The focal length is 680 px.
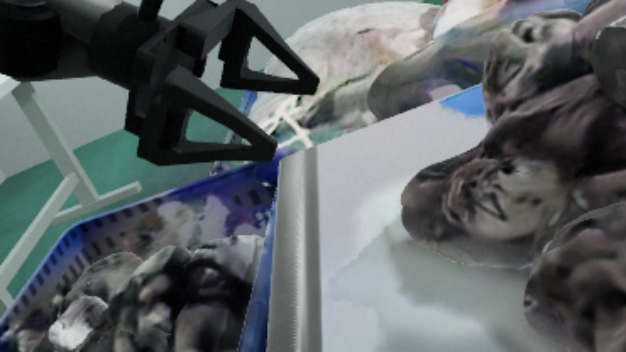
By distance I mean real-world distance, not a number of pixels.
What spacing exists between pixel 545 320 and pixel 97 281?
68.4 cm

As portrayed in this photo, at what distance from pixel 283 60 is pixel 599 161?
0.751 ft

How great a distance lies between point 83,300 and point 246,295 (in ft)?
0.695

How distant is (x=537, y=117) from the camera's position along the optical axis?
0.364 meters

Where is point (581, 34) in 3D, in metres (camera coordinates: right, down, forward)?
(0.134, -0.072, 0.373)

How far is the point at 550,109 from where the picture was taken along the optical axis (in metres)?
0.357

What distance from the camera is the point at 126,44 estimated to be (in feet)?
1.450

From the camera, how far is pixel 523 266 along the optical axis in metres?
0.381

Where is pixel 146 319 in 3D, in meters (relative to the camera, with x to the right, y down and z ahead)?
(-0.192, 0.164, 0.765)

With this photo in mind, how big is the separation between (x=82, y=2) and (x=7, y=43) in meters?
0.056

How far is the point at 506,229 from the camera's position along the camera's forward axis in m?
0.371

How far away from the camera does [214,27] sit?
45.4 cm

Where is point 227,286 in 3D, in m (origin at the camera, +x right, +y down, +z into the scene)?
(-0.101, 0.127, 0.782)

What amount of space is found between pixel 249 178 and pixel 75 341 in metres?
0.365

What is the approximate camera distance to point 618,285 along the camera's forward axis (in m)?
0.290

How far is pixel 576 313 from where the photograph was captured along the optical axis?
309 millimetres

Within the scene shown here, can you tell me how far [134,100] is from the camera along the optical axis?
0.430 meters
